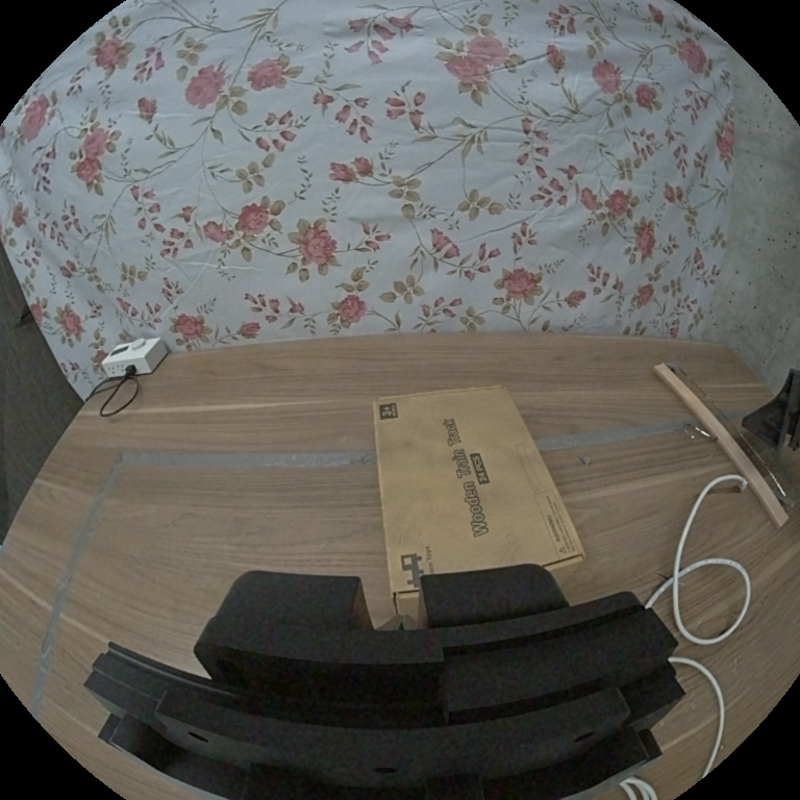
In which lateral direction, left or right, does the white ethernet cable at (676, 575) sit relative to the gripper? right
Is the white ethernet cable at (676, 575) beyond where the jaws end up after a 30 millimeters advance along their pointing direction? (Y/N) Y
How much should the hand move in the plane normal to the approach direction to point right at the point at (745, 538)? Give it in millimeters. right: 420 and down: 85
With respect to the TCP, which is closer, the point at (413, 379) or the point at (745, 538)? point at (413, 379)
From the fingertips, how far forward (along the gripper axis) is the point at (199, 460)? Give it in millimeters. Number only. 230
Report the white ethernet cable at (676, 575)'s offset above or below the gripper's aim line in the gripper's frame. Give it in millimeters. down: 69
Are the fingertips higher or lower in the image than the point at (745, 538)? lower
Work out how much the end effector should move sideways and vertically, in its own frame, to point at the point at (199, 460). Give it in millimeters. left: 246 and down: 24
